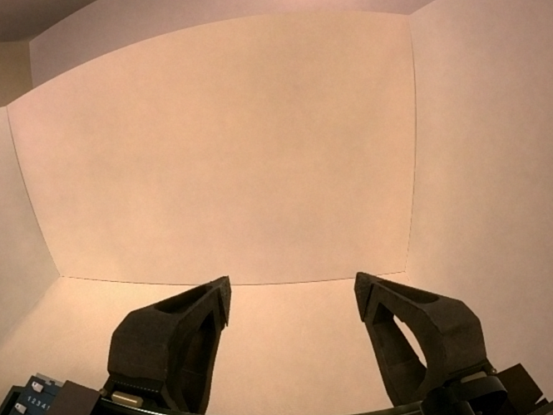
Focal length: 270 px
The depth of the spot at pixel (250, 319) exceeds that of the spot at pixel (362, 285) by 42.4 centimeters.
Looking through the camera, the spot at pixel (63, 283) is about 68.8 centimeters away.
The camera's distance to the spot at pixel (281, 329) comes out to 52.2 centimeters.
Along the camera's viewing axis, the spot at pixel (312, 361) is 44.1 centimeters out.
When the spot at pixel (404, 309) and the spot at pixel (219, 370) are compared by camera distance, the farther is the spot at pixel (219, 370).
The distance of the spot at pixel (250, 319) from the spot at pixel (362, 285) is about 48.2 centimeters.
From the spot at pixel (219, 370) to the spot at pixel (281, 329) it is 15.6 centimeters.
